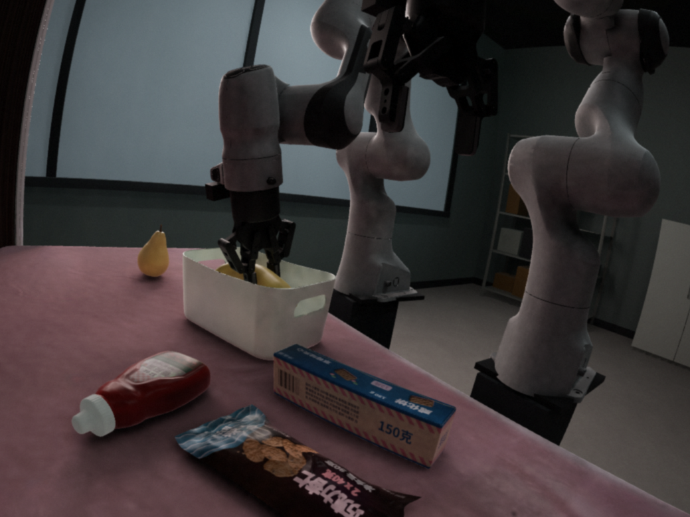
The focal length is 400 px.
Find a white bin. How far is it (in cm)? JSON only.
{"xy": [256, 318], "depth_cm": 52.2}
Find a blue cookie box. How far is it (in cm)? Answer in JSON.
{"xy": [380, 410], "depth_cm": 36.9}
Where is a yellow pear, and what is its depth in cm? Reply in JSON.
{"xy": [155, 253], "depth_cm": 81.0}
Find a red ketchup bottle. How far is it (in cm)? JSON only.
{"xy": [141, 381], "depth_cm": 35.9}
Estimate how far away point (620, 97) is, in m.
0.480
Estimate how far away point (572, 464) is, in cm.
34.1
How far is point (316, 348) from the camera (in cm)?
60.7
